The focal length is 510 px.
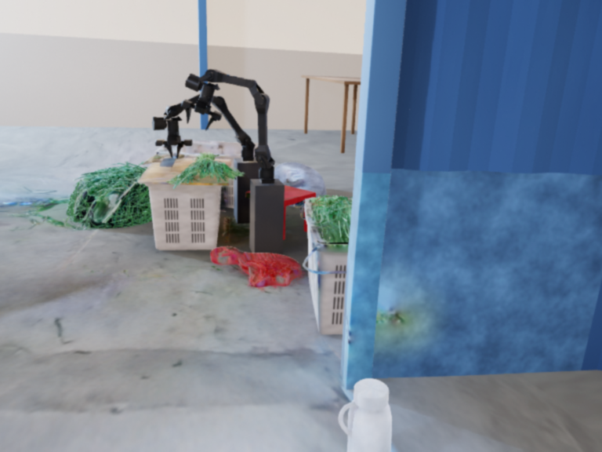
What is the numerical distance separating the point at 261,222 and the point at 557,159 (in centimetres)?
141.2

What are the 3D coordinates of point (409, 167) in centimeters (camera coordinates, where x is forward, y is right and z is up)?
(134.7, 28.6, 15.4)

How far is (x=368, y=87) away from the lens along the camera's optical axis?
4.026 feet

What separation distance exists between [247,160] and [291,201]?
0.438m

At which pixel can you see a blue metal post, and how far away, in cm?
(382,13), 117.5 cm

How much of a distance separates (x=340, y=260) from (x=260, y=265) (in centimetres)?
65.7

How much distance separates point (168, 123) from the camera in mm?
2733

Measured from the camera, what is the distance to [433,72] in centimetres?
126.9

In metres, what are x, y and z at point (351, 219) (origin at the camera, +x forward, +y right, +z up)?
(1.414, 0.139, 0.018)

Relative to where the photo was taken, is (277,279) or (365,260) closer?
(365,260)

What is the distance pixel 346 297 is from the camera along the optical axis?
1.464 m

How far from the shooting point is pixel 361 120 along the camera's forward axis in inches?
50.98

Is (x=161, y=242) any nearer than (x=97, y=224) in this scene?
Yes

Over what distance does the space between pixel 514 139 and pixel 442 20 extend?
0.364 meters

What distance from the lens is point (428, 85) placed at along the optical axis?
1280 millimetres

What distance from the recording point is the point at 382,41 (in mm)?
1193

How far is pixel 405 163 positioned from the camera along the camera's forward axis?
4.416 feet

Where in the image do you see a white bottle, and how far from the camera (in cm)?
[368,385], 114.5 cm

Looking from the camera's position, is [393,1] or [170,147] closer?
[393,1]
